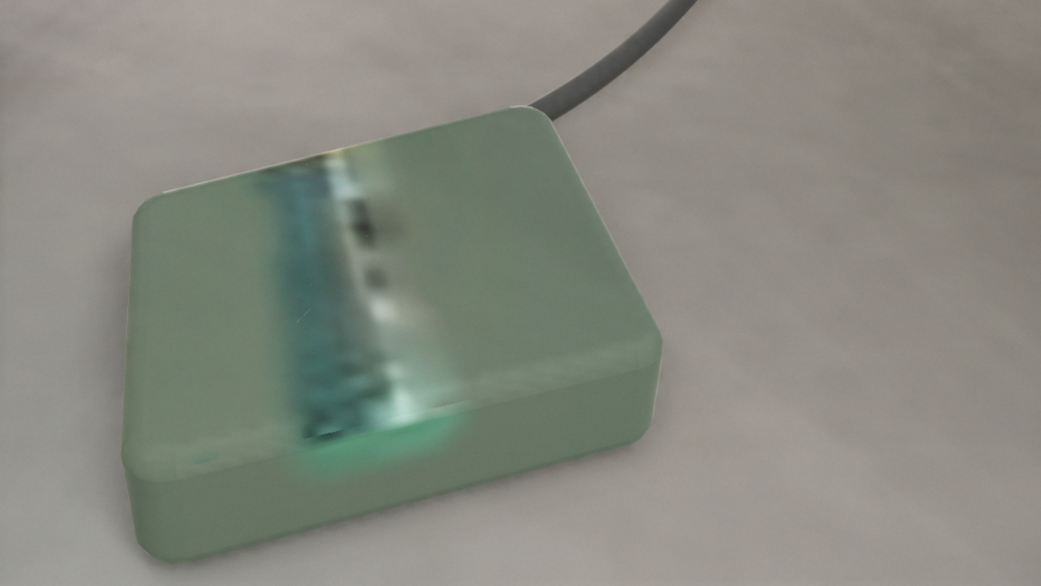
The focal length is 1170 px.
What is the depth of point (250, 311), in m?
0.17
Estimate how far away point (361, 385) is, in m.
0.15
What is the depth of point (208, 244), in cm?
17.7
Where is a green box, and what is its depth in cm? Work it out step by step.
Position in the image: (353, 325)
Edge pixels: (123, 391), (622, 258)
Size in the image = sqrt((622 - 123)^2 + (391 - 258)^2) = 516 px
True size: about 7.4 cm
Distance from the camera = focal length * true size / size in the image = 1170 * 7.4 / 516 = 16.8 cm
